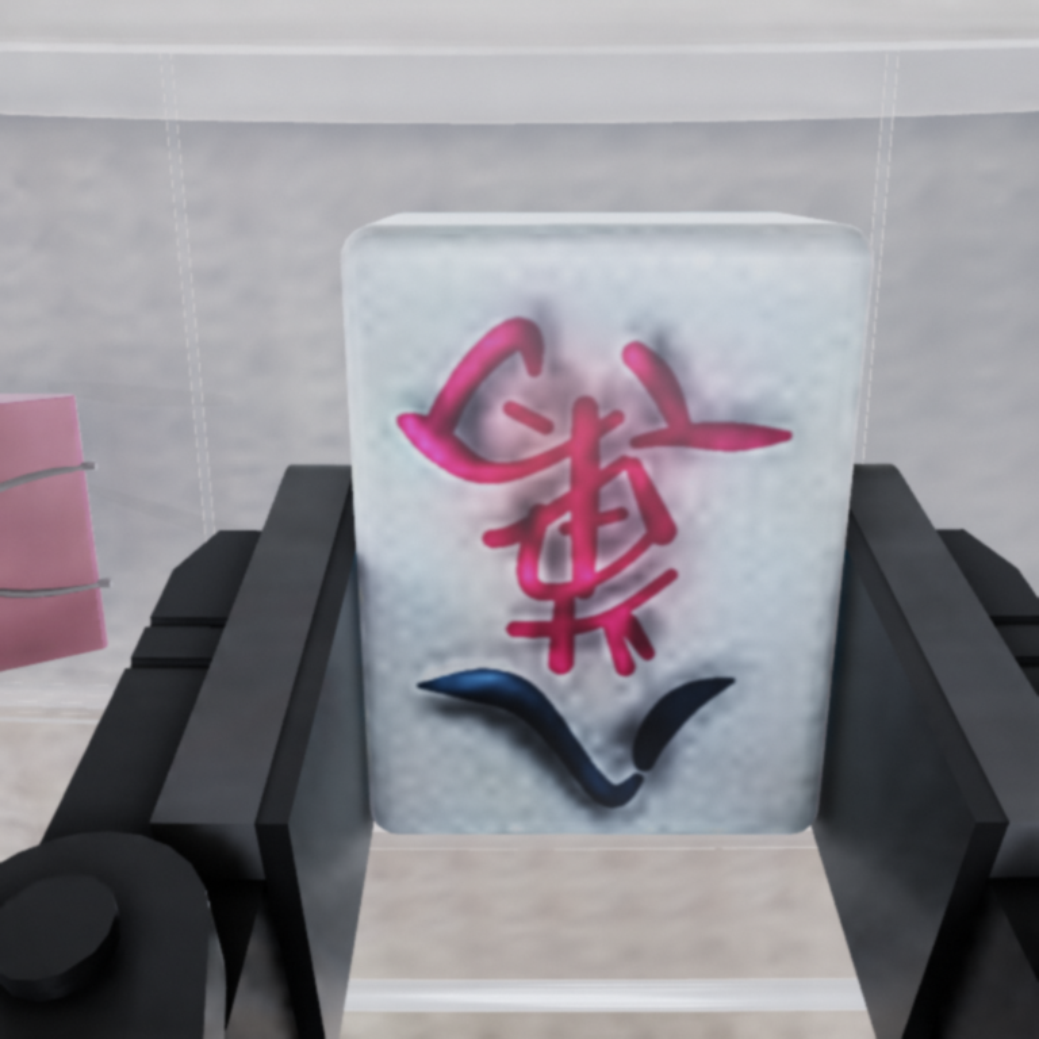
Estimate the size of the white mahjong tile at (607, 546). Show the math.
True size ~ 4.2 cm
Edges: (607, 212), (607, 834)
Apparent size = 834 - 212 = 622 px
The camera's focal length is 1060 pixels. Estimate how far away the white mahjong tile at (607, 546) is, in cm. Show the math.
Distance from the camera = focal length * true size / apparent size = 1060 * 4.2 / 622 = 7.2 cm
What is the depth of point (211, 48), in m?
0.058
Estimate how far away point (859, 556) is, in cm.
6.9
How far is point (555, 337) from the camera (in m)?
0.064
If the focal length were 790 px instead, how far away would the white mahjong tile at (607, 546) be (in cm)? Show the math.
Distance from the camera = focal length * true size / apparent size = 790 * 4.2 / 622 = 5.3 cm
